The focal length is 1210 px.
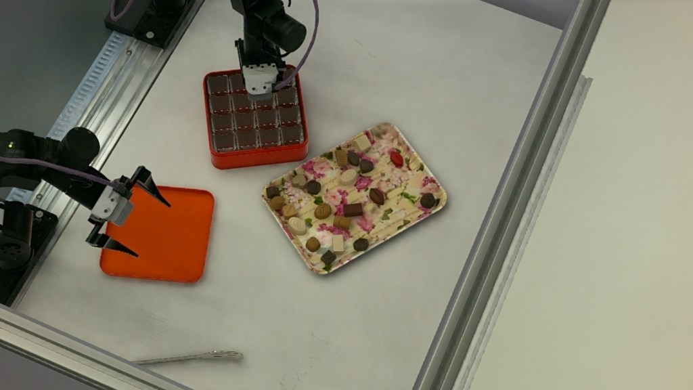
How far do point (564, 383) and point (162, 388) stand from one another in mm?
1912

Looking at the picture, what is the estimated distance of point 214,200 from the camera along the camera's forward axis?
2256 mm

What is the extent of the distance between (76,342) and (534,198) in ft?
4.790

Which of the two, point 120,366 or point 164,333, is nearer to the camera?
point 120,366

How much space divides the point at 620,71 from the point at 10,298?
1.874m

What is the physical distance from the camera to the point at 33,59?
7.928 feet

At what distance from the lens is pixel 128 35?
2.436 m

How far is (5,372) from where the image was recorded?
1.443m

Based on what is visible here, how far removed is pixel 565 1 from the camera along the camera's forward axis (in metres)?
2.431

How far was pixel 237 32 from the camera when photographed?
2448 millimetres

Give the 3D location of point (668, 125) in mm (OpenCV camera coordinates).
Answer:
(866, -186, 3262)

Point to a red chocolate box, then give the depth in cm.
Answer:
(278, 156), 228.5 cm

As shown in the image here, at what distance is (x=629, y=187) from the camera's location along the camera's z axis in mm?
3171

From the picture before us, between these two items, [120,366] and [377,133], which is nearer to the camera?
[120,366]

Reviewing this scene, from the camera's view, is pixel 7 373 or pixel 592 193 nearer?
pixel 7 373

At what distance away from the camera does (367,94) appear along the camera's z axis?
2387mm

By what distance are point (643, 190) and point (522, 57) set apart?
88.5 centimetres

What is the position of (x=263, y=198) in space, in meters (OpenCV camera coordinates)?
(-0.154, 0.007, 2.255)
